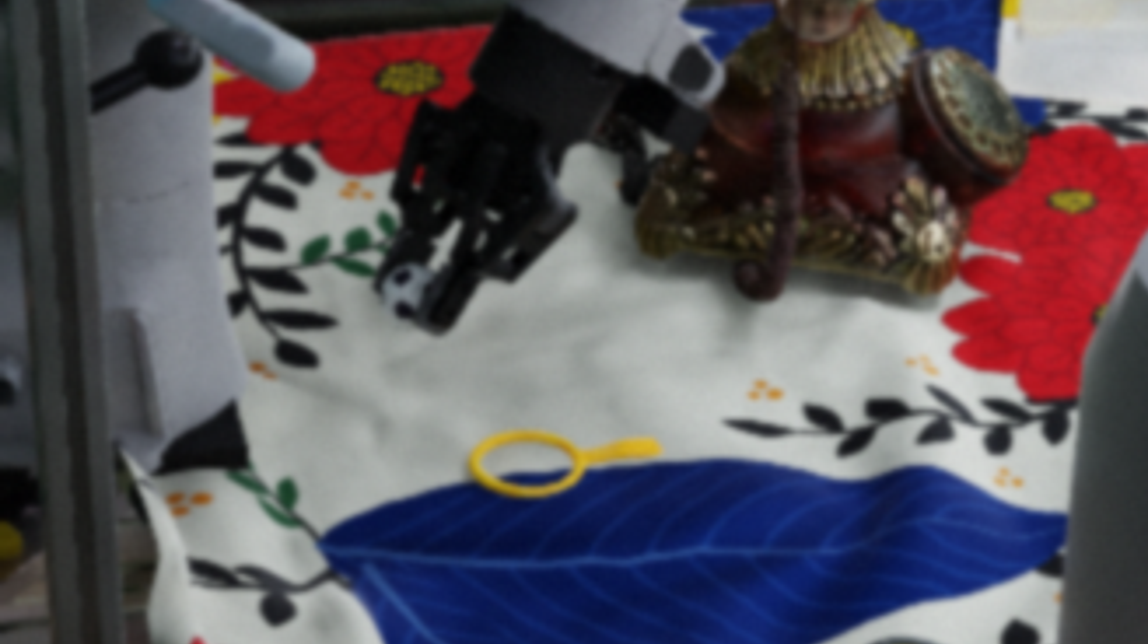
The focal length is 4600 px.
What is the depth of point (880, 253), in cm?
259.5
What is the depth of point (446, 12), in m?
4.321
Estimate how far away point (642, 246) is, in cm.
262.1
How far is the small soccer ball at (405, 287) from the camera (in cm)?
243.9
